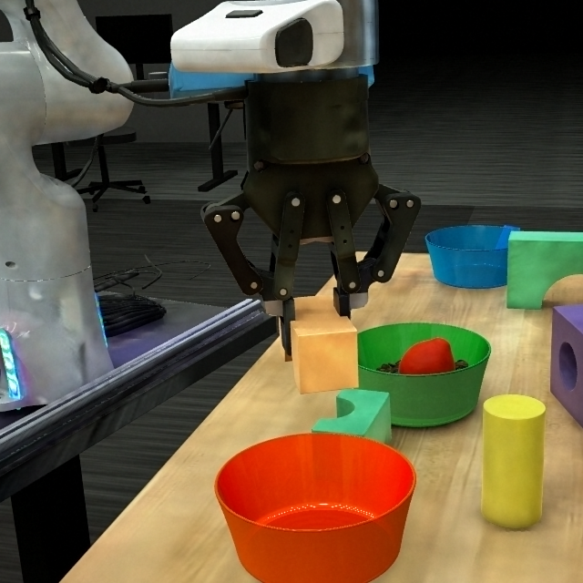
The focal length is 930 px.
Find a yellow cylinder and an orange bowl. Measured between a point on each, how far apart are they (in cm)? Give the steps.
Yellow cylinder: at (504, 508), depth ≈ 58.2 cm
Orange bowl: at (294, 526), depth ≈ 58.9 cm
Offset in the image plane ≈ 13.1 cm
Depth offset = 58.9 − 58.2 = 0.7 cm
Total distance = √(offset in the image plane² + depth offset²) = √(13.1² + 0.7²) = 13.1 cm
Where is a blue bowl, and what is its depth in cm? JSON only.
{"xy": [470, 256], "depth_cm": 103.9}
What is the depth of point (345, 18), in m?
0.515
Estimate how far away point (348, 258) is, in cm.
58.2
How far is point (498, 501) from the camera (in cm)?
58.2
